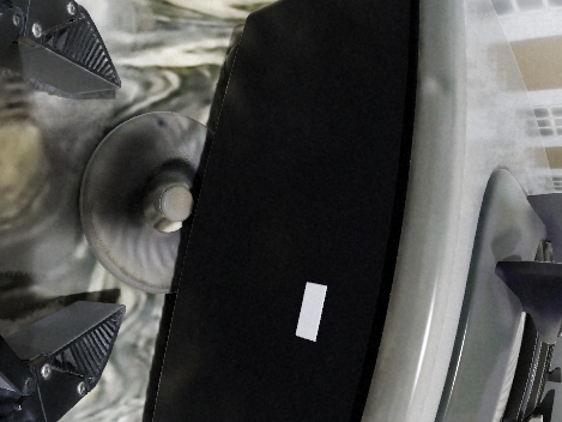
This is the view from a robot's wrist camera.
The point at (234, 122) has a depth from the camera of 19.9 cm.
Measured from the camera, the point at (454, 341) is 12.3 cm away.
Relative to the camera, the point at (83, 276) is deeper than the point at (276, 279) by 3.7 cm.
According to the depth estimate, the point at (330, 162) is 14.9 cm from the camera.
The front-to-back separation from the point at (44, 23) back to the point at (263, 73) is 9.2 cm.
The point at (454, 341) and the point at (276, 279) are 7.1 cm apart.
